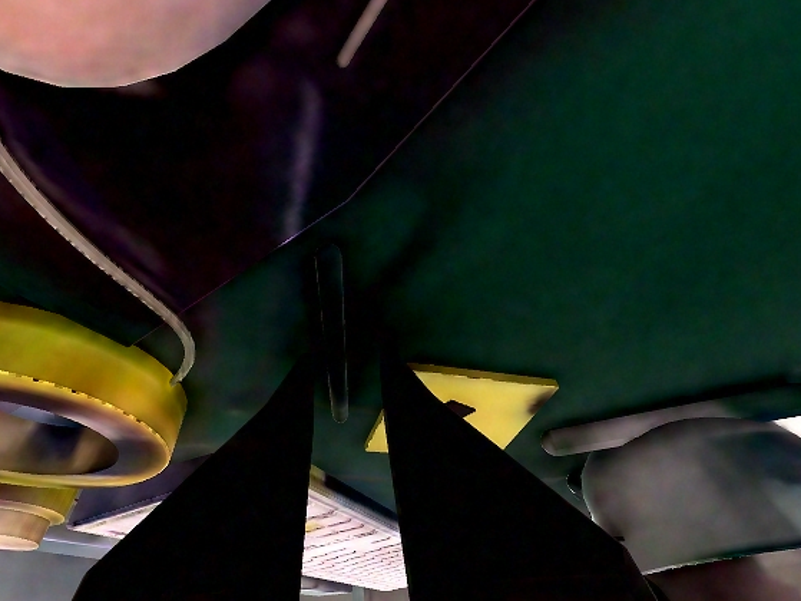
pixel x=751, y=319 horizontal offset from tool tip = 0.141 metres to the right
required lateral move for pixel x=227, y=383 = left
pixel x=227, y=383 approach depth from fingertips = 0.013 metres
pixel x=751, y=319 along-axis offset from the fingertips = 0.006 metres
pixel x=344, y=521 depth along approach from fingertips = 0.026 metres
